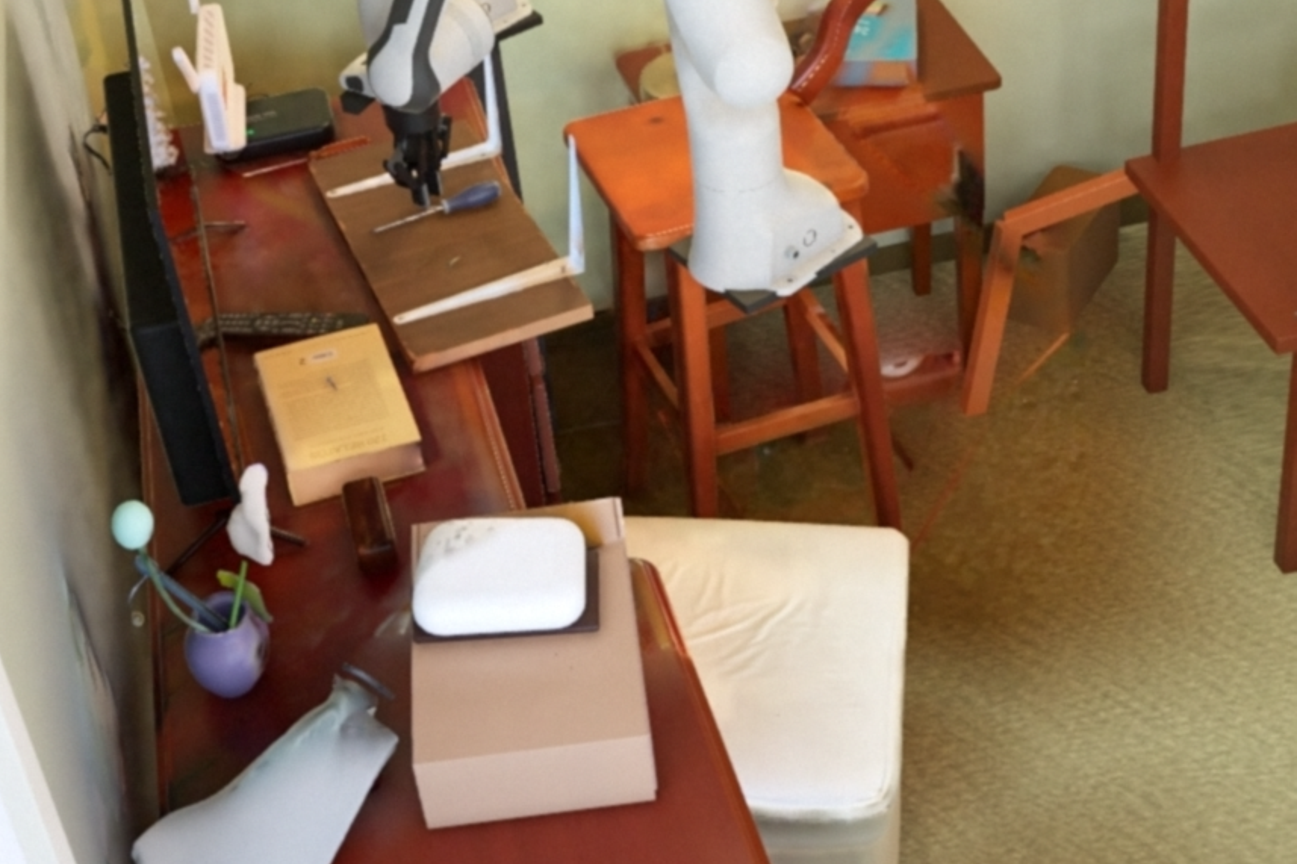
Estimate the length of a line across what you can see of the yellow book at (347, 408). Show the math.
True size ≈ 15.8 cm
Edge pixels: (272, 430), (404, 393)
Apparent size = √((404 − 272)² + (430 − 393)²) = 137 px
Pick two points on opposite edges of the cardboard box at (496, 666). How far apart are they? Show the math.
True size ≈ 22.0 cm
Edge pixels: (411, 677), (638, 648)
Apparent size = √((638 − 411)² + (677 − 648)²) = 229 px
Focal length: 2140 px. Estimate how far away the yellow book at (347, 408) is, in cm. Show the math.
Distance = focal length × true size / apparent size = 2140 × 15.8 / 137 = 246.8 cm
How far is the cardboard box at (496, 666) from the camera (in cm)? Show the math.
Distance = focal length × true size / apparent size = 2140 × 22.0 / 229 = 205.6 cm
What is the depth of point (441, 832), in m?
2.011
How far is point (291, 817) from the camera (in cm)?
198.9
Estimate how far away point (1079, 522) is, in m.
3.386
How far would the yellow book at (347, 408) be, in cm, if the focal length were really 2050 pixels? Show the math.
Distance = focal length × true size / apparent size = 2050 × 15.8 / 137 = 236.4 cm
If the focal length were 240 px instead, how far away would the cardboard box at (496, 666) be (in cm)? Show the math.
Distance = focal length × true size / apparent size = 240 × 22.0 / 229 = 23.1 cm
